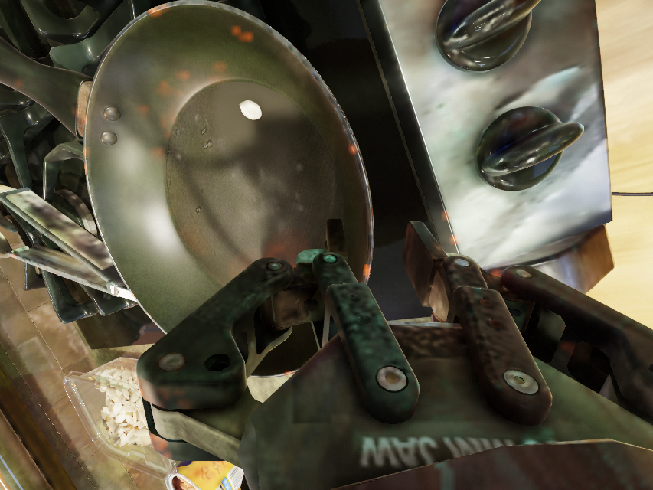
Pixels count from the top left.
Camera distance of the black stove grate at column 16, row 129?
34.9 centimetres
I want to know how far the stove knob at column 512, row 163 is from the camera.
20.2 centimetres
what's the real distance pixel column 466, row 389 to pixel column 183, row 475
47.7 centimetres
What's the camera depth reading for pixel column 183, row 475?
43.7 centimetres
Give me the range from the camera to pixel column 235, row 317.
9.6 centimetres
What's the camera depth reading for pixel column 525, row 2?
18.3 centimetres
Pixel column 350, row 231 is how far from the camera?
19.7 centimetres
